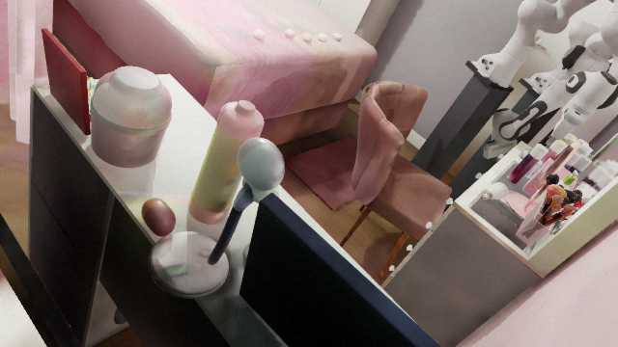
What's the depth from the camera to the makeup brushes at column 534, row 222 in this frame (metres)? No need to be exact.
1.3 meters

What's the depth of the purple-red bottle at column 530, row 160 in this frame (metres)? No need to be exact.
1.6 meters

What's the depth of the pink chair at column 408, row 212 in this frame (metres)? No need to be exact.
1.8 meters

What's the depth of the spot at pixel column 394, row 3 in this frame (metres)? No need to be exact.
3.1 meters

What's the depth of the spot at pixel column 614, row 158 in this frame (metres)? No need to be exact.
1.5 meters

